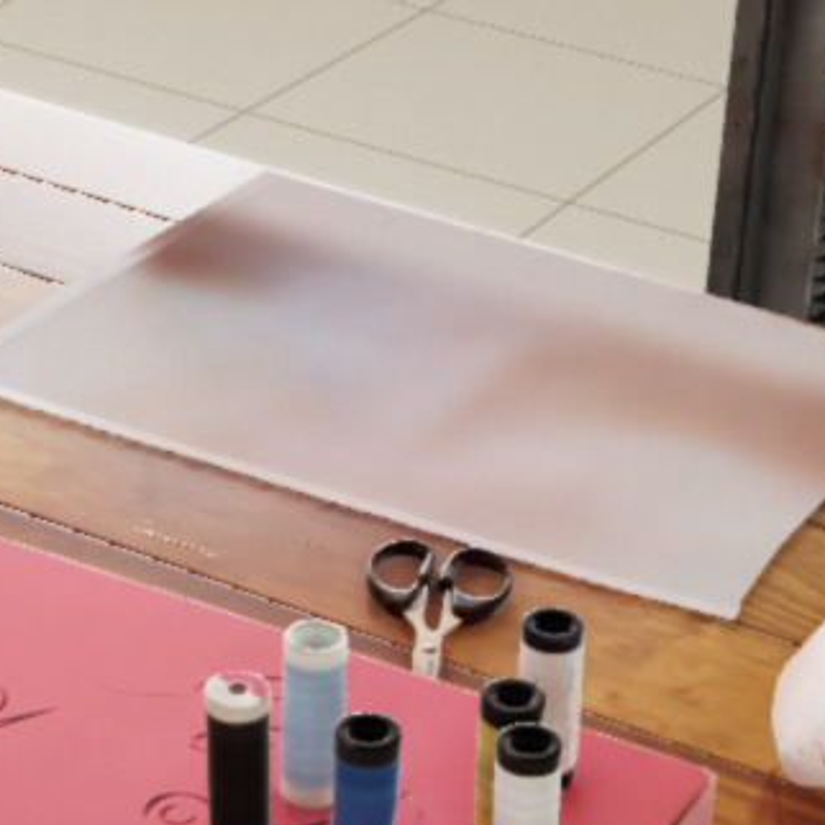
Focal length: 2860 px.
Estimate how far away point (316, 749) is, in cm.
83.8
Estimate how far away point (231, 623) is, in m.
0.933
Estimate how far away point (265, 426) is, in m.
1.264
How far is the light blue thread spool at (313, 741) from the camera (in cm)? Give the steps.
Physical span ≈ 5.8 cm
Opposite edges: (312, 809), (315, 620)
Apparent span = √((315 - 312)² + (809 - 620)²) = 189 px
Depth = focal length · physical span / apparent span = 2860 · 5.8 / 189 = 87.8 cm
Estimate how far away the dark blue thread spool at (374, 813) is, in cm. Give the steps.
Physical span ≈ 1.8 cm
Opposite edges: (333, 811), (397, 815)
Apparent span = √((397 - 333)² + (815 - 811)²) = 64 px
Depth = focal length · physical span / apparent span = 2860 · 1.8 / 64 = 80.4 cm
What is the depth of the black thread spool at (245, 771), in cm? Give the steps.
Physical span ≈ 1.8 cm
Opposite edges: (207, 771), (271, 771)
Apparent span = 271 - 207 = 64 px
Depth = focal length · physical span / apparent span = 2860 · 1.8 / 64 = 80.4 cm
